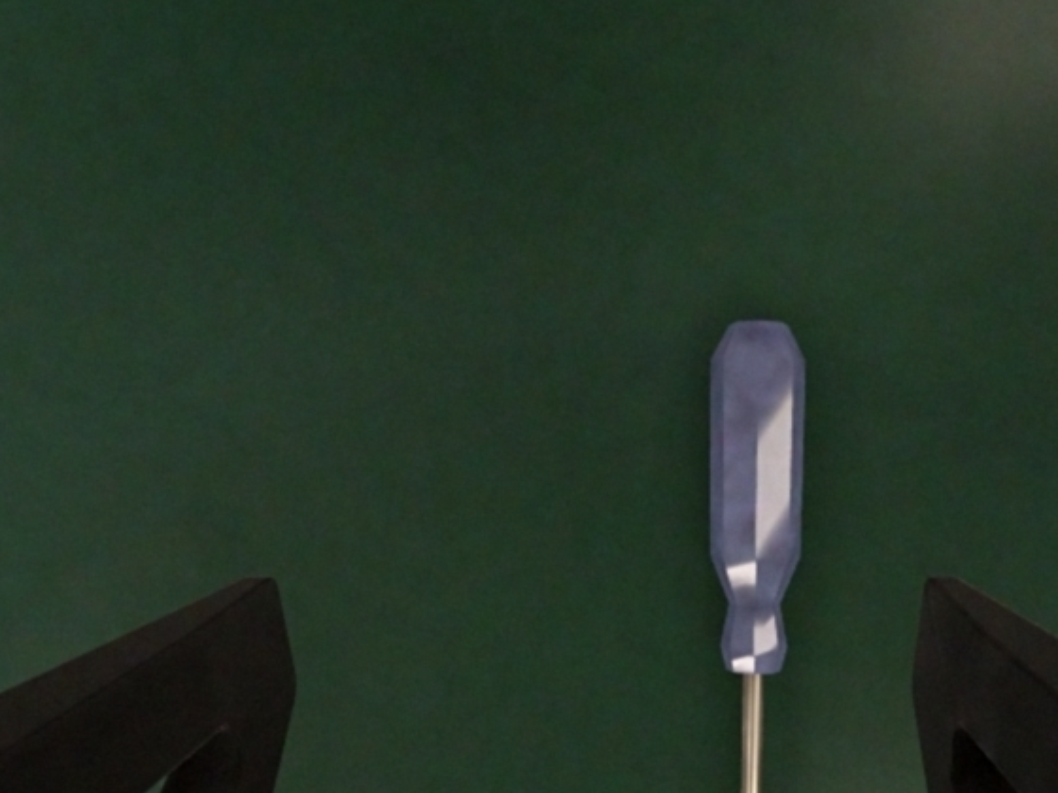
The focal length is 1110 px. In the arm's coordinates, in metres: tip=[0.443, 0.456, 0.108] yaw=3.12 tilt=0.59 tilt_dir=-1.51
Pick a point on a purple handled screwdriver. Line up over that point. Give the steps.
Purple handled screwdriver: at (750, 450)
Going straight down, the gripper lands at: (653, 586)
Error right in the picture ~ 0.017 m
Error up in the picture ~ 0.022 m
Picture right, in the arm's axes = (cos(yaw), sin(yaw)) = (cos(3.12), sin(3.12)) = (-1.000, 0.022)
Picture up, in the arm's axes = (-sin(yaw), cos(yaw)) = (-0.022, -1.000)
Move = error right * picture right + error up * picture up = 0.017 * (-1.000, 0.022) + 0.022 * (-0.022, -1.000) = (-0.017, -0.022) m
Goal = tip + move = (0.443, 0.456) + (-0.017, -0.022) = (0.426, 0.434) m
Length of the move = sqrt((-0.017)**2 + (-0.022)**2) = 0.028 m
Lined up before moving (within 0.02 m)? 0.028 >= 0.02, so no
